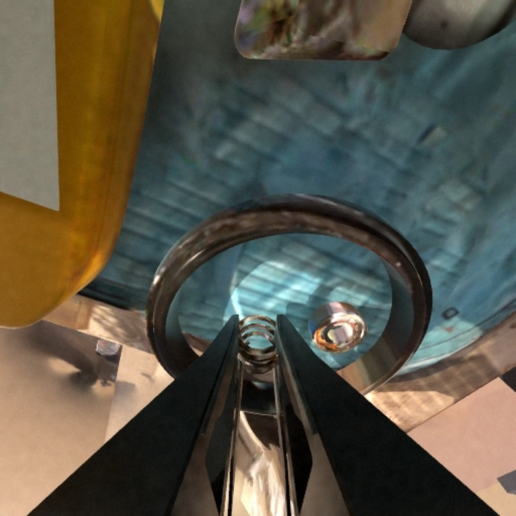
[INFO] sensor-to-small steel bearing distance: 0.122 metres.
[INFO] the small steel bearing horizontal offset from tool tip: Right: 0.054 metres.
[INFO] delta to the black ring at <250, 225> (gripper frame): Left: 0.002 metres, up: 0.048 metres, forward: 0.007 metres.
